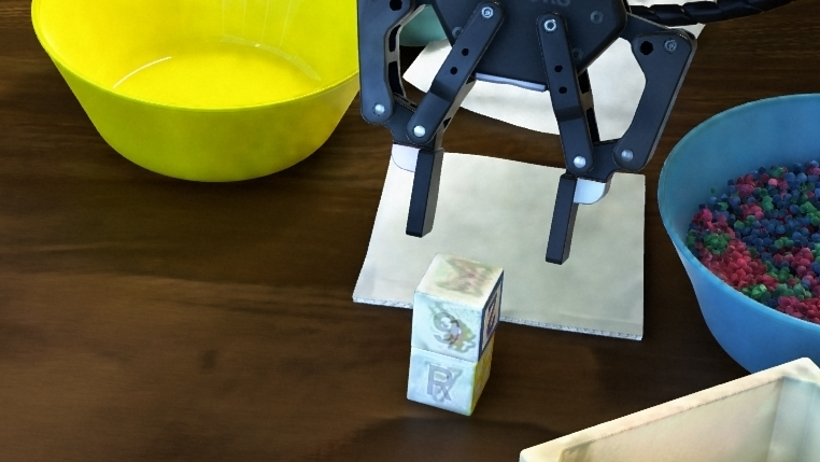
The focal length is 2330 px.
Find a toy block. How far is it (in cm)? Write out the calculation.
Position in the image: (474, 302)
Edge pixels: (444, 355), (468, 259)
Span in the image = √((468 − 444)² + (355 − 259)²) = 99 px
True span ≈ 4.1 cm
Distance from the camera = focal length × true span / span in the image = 2330 × 4.1 / 99 = 96.5 cm
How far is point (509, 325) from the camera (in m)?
1.04
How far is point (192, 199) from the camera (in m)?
1.11
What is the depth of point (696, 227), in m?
1.03
